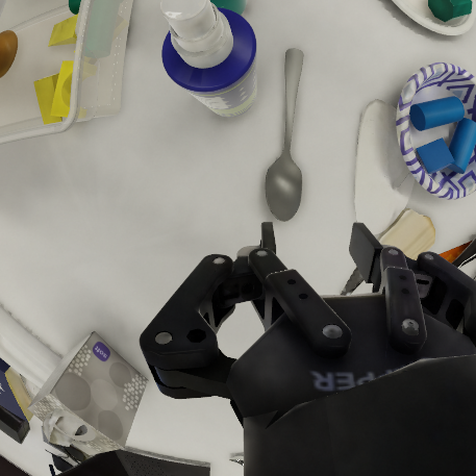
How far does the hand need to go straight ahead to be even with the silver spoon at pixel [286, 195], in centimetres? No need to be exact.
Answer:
11 cm
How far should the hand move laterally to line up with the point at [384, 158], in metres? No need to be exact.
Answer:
right 0.10 m
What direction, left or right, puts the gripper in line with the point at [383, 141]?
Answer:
right
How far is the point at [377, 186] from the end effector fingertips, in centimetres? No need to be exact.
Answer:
15 cm
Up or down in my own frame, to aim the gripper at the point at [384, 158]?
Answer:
up
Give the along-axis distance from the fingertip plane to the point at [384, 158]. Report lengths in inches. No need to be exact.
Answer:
5 in
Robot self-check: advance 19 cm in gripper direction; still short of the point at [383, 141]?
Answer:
no
